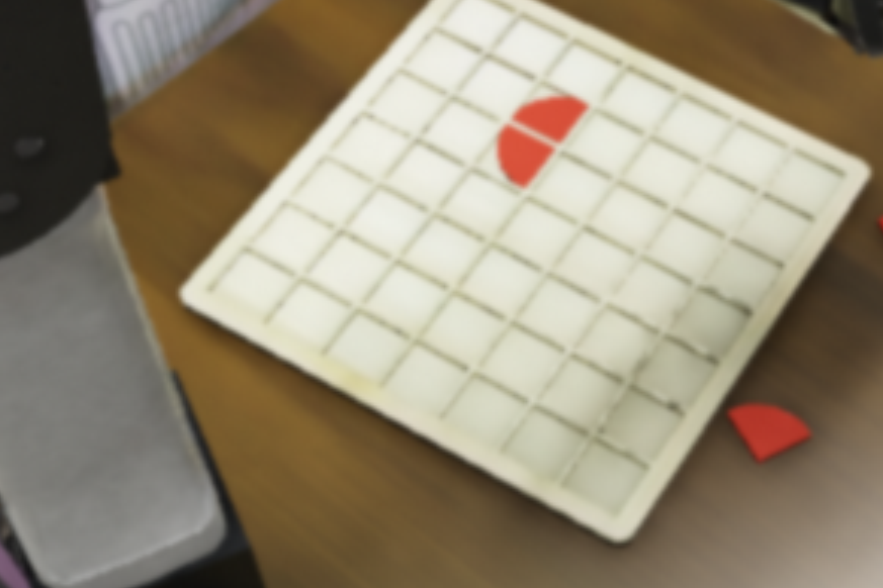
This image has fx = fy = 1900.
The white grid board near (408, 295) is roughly 21.9 centimeters across.
